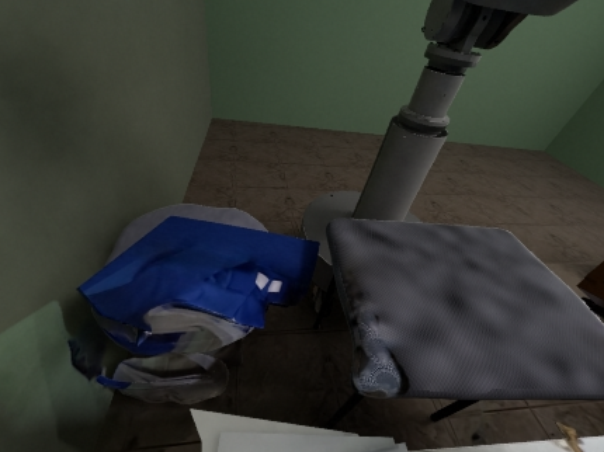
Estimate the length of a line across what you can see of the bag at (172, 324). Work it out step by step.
Actual span ≈ 9.0 cm
Opposite edges: (172, 308), (172, 352)
Span in the image = 352 − 308 = 44 px
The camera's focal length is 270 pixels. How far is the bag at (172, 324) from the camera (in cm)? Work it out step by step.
Distance from the camera = focal length × actual span ÷ span in the image = 270 × 9.0 ÷ 44 = 55.2 cm
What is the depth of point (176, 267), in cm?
57.2
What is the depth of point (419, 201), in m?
1.896
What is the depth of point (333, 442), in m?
0.177
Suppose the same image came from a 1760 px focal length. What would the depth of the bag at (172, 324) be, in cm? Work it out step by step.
Distance from the camera = focal length × actual span ÷ span in the image = 1760 × 9.0 ÷ 44 = 360.0 cm
